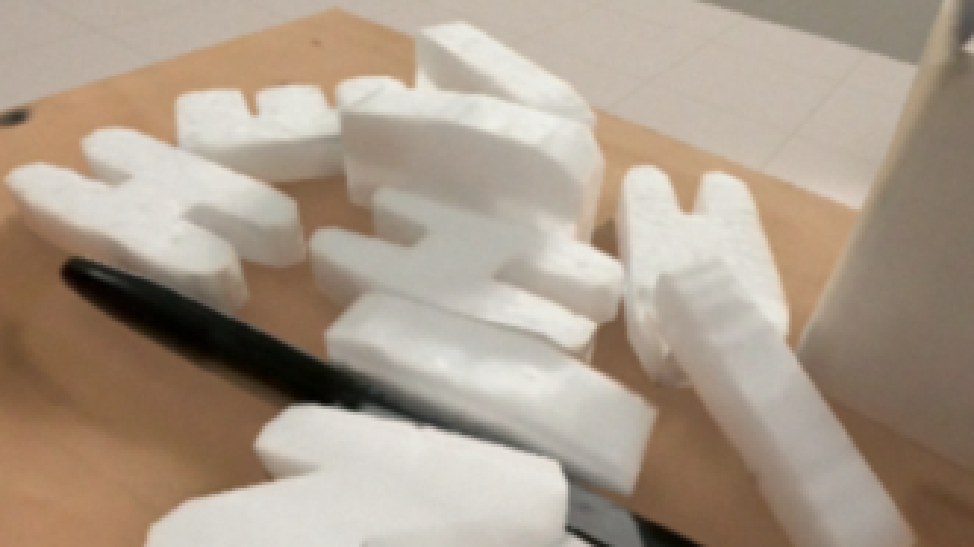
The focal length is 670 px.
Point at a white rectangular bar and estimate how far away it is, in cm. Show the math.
Position in the image: (722, 345)
Opposite edges: (732, 450), (817, 393)
Apparent size = √((817 − 732)² + (450 − 393)²) = 102 px
Physical size ≈ 1.8 cm
Distance from the camera = focal length × physical size / apparent size = 670 × 1.8 / 102 = 11.8 cm
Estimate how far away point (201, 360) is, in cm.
12.6
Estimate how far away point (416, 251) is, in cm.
14.7
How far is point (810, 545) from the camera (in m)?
0.11
